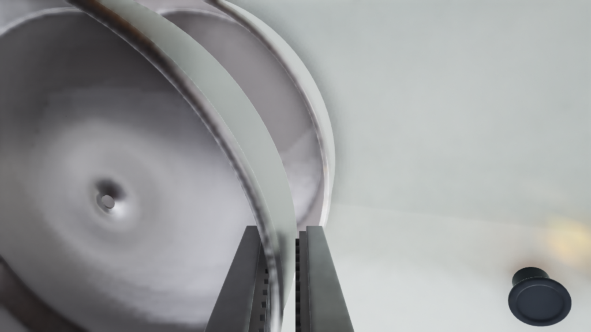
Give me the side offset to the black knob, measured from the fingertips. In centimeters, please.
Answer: 11.3 cm to the right
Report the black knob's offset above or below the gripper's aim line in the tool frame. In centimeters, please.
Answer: 4.6 cm down
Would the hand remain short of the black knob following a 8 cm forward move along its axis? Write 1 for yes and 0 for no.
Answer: 0
